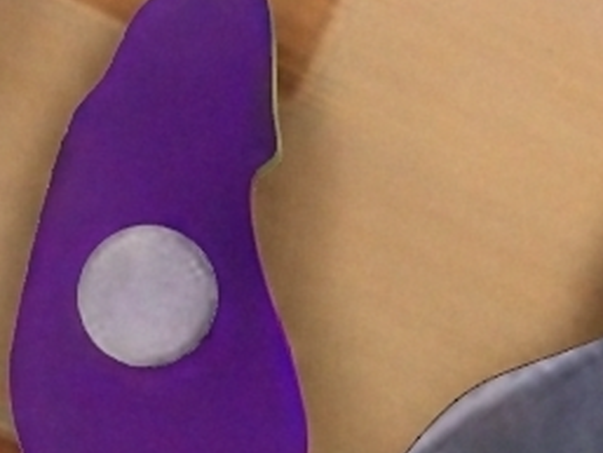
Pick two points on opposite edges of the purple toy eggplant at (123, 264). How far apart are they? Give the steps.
True size ≈ 2.9 cm
Edge pixels: (25, 273), (260, 253)
Size in the image = √((260 − 25)² + (273 − 253)²) = 236 px
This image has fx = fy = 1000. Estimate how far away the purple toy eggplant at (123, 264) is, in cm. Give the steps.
Depth = focal length × true size / size in the image = 1000 × 2.9 / 236 = 12.3 cm
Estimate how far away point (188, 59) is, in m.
0.121
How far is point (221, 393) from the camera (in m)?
0.119
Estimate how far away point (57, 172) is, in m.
0.122
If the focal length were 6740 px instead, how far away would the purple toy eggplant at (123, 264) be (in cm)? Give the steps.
Depth = focal length × true size / size in the image = 6740 × 2.9 / 236 = 82.8 cm
